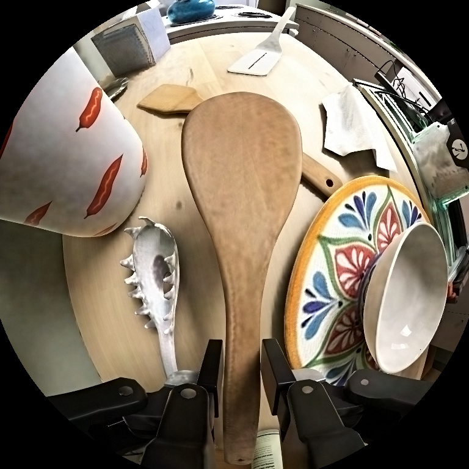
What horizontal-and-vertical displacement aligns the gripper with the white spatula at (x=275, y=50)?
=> Right: 7.6 cm, up: 43.5 cm.
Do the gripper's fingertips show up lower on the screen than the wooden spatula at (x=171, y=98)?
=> Yes.
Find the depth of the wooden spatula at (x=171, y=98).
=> ~17.0 cm.
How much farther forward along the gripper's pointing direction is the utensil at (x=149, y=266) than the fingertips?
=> ~6.2 cm.
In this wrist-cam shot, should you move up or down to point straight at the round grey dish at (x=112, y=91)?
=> Up.
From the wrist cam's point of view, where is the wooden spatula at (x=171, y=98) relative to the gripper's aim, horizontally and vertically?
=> Left: 9.0 cm, up: 25.7 cm.
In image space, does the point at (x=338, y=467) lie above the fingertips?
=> No.
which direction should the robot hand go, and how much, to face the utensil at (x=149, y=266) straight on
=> Left: 8.2 cm, up: 4.1 cm.
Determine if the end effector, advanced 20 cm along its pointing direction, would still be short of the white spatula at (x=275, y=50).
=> No.
